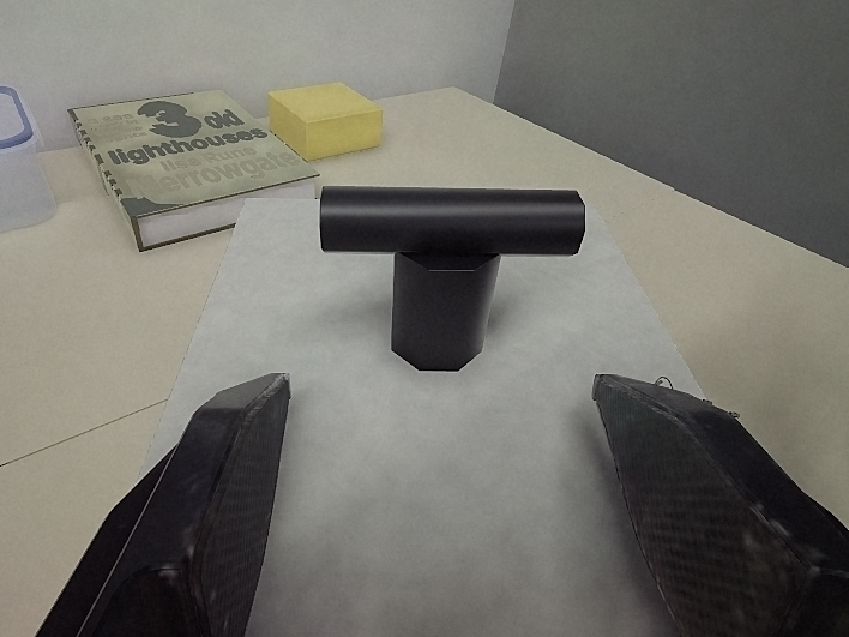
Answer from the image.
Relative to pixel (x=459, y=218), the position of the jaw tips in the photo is lower.
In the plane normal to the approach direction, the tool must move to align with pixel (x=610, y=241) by 6 centimeters to the right and 1 centimeter up.
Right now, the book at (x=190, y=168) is 43 centimeters from the gripper tips.
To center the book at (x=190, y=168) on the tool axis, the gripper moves 19 centimeters to the left and 3 centimeters down.
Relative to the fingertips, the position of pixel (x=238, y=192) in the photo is higher.
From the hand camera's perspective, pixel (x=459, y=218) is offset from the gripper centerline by 3 centimeters up.
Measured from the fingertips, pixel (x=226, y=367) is 5 centimeters away.
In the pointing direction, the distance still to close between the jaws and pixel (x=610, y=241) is 7 centimeters.
